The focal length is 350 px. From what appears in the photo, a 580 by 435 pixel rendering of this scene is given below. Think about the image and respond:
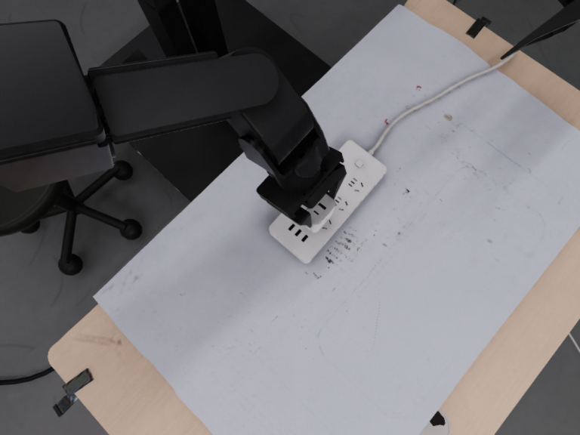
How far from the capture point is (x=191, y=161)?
3.385ft

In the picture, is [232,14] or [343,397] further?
[232,14]

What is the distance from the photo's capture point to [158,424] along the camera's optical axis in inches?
21.23

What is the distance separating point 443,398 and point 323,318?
0.698 ft

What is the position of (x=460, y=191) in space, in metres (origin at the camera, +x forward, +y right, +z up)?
(0.611, 0.296, 0.045)

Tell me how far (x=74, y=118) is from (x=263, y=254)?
393 mm

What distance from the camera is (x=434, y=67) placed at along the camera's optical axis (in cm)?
67.3

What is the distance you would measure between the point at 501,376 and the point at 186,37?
3.093 feet

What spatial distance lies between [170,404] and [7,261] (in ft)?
3.422

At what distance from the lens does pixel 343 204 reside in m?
0.580

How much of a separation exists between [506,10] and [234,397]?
5.757 feet

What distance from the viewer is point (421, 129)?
0.641 metres

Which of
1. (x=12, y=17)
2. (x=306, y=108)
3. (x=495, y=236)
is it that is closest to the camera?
(x=306, y=108)

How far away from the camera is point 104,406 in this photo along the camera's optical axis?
0.546 m

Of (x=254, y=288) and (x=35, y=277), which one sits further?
(x=35, y=277)

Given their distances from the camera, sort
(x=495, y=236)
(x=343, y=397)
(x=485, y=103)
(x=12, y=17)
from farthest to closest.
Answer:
(x=12, y=17)
(x=485, y=103)
(x=495, y=236)
(x=343, y=397)

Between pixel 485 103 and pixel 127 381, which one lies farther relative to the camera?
pixel 485 103

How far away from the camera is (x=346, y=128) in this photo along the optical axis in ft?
2.109

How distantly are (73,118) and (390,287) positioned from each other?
0.493 metres

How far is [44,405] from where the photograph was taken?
110.0cm

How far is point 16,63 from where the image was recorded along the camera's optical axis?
0.217 m

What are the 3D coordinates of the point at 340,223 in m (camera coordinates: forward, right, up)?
(0.572, 0.083, -0.010)

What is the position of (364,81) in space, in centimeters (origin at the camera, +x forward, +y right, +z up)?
(66.7, 14.1, 25.7)
